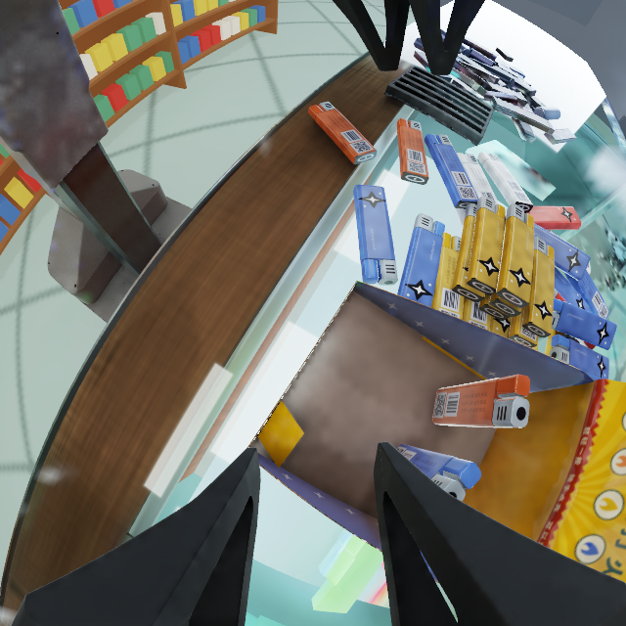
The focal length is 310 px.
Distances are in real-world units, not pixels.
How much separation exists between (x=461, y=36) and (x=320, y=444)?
255mm

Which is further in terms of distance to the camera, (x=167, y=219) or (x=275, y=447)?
(x=167, y=219)

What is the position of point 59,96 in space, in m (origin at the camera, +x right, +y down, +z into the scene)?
(-0.417, -0.356, 0.302)

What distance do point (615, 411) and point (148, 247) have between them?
997 mm

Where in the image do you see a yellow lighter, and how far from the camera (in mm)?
(476, 278), 187 mm

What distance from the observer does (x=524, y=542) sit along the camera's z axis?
0.031 m

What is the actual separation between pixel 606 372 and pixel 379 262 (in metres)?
0.239

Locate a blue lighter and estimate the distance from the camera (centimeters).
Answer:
[370, 234], 21.6 centimeters

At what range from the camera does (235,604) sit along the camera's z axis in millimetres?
52

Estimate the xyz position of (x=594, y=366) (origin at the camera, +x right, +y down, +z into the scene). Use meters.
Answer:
(0.245, 0.046, 0.191)

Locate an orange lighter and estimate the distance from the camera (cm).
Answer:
(414, 148), 25.1 cm

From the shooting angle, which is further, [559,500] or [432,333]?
[432,333]

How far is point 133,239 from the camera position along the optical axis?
2.425 ft

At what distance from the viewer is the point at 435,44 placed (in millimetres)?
109

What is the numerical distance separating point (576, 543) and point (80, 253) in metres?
1.104

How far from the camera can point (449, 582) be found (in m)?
0.032

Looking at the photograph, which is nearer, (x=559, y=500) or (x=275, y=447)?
(x=559, y=500)

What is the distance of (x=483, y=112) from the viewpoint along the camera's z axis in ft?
0.970

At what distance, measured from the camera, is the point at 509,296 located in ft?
0.586

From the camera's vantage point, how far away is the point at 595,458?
0.096m

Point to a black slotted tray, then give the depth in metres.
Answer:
[453,116], 0.276 metres
